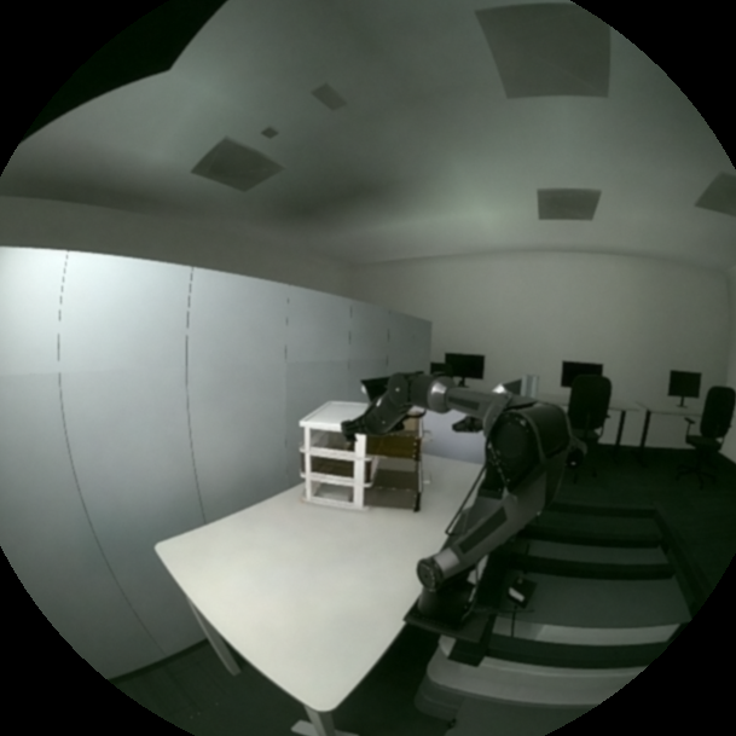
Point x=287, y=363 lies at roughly 1066mm from the camera.
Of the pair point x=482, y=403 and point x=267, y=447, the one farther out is point x=267, y=447.
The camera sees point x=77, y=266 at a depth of 408mm.
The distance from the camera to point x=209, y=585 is 433mm.
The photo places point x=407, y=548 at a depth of 657mm.
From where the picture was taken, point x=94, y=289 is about 463mm away.
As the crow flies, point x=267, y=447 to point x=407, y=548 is 628mm.
